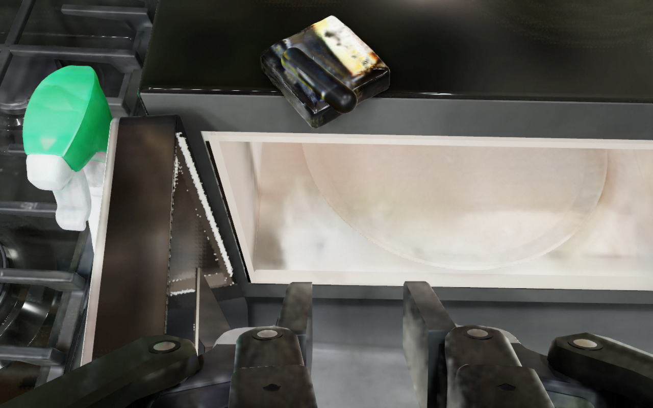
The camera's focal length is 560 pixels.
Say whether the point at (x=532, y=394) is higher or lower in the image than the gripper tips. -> lower
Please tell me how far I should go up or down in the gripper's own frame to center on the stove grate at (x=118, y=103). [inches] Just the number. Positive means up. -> 2.7
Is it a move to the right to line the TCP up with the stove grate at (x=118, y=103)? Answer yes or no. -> no
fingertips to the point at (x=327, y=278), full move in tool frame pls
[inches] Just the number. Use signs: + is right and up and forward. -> [-0.3, -3.1, 12.4]
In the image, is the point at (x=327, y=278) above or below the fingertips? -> above
